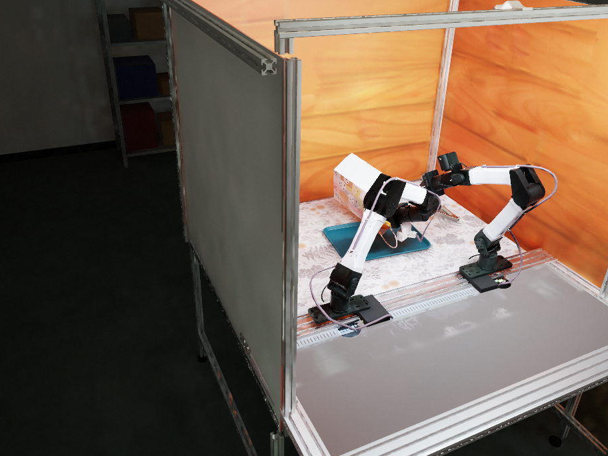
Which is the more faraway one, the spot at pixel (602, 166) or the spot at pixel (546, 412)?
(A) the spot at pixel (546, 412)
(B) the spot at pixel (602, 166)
(A) the spot at pixel (546, 412)

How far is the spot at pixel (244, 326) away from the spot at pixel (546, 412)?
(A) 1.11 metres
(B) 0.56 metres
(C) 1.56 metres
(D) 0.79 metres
(C) 1.56 metres

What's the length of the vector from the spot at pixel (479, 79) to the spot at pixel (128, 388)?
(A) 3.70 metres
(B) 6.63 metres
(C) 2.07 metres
(C) 2.07 metres

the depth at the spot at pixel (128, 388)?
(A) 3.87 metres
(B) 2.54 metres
(B) 2.54 metres

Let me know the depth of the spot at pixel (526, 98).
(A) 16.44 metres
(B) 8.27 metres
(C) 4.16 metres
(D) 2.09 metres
(D) 2.09 metres

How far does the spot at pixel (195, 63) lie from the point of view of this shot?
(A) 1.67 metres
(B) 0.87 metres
(A) 1.67 metres

